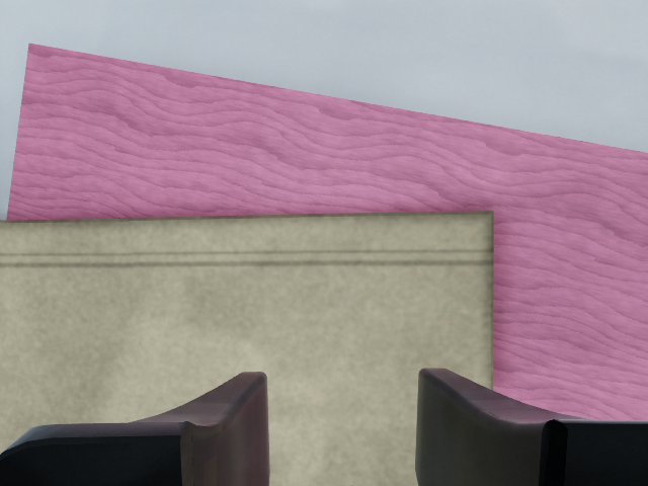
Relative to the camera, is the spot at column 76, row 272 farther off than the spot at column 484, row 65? Nope.
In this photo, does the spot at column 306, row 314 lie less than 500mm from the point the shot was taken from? Yep.
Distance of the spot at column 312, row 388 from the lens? 233mm.
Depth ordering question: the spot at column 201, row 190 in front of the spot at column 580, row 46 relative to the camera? Yep.
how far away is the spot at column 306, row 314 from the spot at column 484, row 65 152mm.
